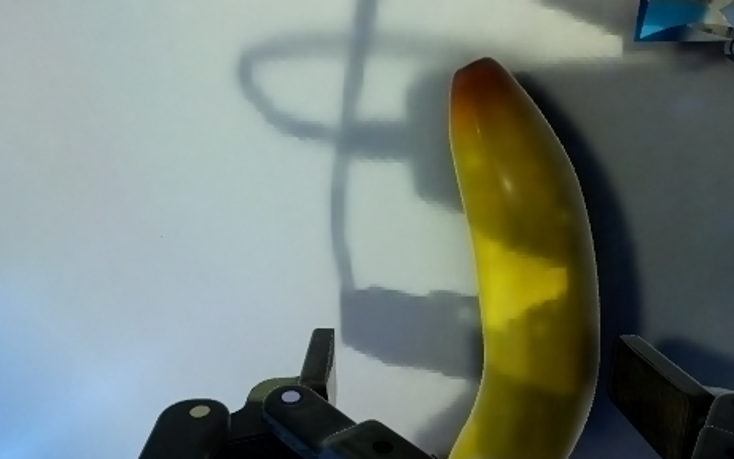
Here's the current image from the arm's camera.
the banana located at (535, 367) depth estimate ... 0.148 m.
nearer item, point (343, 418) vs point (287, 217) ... Point (343, 418).
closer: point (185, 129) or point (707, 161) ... Point (707, 161).
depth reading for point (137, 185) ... 0.241 m.
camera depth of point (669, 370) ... 0.127 m.
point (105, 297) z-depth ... 0.279 m.
